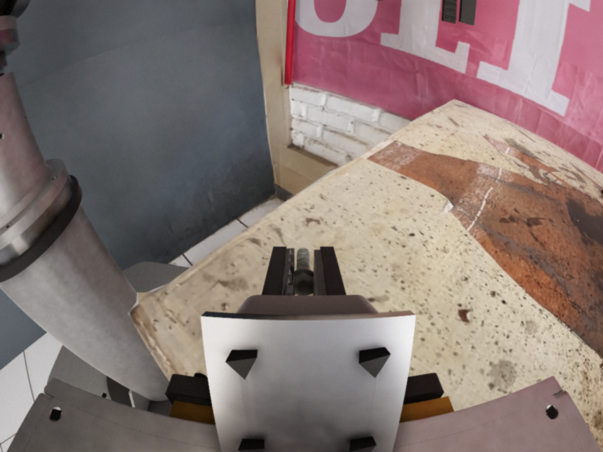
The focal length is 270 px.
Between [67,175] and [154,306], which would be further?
[67,175]

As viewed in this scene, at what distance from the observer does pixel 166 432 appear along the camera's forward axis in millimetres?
41

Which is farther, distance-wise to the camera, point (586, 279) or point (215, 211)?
point (215, 211)

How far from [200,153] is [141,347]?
802mm

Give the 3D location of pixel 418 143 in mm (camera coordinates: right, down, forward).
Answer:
(157, -111, 336)

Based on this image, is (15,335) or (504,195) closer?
(504,195)

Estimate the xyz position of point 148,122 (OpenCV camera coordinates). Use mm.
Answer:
(-488, -330, 737)

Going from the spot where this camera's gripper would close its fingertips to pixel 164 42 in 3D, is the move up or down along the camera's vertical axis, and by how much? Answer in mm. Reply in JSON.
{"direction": "up", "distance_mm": 597}

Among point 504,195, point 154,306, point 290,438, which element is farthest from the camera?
point 504,195

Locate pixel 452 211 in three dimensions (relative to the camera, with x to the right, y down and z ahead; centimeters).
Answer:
(14.1, -1.4, 23.0)

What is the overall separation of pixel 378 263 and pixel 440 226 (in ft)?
0.250

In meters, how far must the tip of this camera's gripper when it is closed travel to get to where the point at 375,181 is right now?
0.160

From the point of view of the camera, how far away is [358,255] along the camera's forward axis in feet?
0.632

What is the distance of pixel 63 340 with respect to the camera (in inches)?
7.88

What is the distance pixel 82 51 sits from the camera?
0.490m

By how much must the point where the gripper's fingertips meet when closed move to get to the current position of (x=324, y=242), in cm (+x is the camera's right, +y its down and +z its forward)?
(1.6, -1.1, 6.4)

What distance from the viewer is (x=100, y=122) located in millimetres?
611

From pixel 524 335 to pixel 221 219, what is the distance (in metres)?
1.148

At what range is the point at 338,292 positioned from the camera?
10.0 cm

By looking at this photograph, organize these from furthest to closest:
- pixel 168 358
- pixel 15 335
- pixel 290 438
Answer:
pixel 15 335
pixel 168 358
pixel 290 438

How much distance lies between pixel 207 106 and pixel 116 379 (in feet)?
2.908

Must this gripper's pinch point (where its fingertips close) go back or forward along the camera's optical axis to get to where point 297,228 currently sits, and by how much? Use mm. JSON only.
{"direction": "forward", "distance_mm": 75}

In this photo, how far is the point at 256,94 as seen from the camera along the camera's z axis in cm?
102.9

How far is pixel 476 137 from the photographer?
377 mm

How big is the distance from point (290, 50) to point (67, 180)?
0.875 meters

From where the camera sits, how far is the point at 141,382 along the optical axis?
31.0 cm

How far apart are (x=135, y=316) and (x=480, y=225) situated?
0.289 meters
